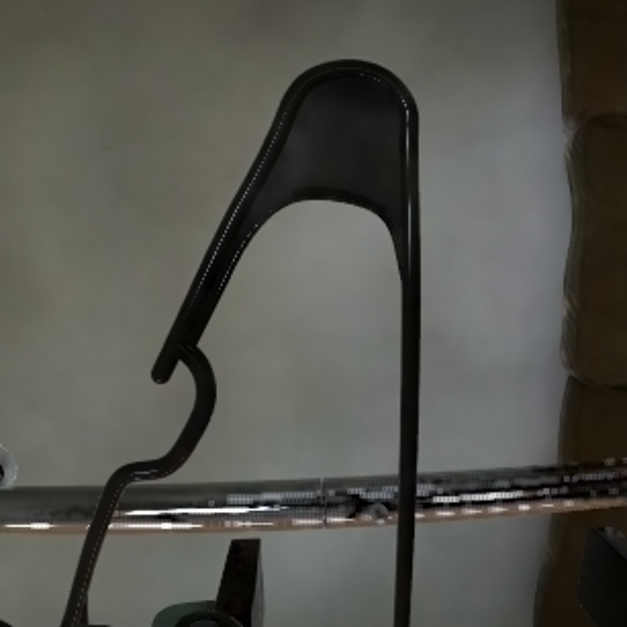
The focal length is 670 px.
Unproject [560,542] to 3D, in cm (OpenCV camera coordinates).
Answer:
(56.4, 50.8, 138.3)

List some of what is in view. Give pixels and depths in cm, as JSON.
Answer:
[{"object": "metal clothing rack", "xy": [464, 485], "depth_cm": 30.2}, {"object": "black clothes hanger", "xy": [340, 156], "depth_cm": 19.0}]

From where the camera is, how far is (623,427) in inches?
50.86

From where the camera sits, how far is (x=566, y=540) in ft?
4.463

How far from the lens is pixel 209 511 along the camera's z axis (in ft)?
0.973

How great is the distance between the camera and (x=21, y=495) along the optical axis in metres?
0.300

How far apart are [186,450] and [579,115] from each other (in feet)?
4.342

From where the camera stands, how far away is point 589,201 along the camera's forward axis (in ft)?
4.145

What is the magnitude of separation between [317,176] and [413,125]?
32 millimetres

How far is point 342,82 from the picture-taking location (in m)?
0.188

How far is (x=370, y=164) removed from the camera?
0.191m

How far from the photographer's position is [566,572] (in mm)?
1325

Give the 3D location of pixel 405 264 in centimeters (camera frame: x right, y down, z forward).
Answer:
(2.7, -1.4, 19.3)
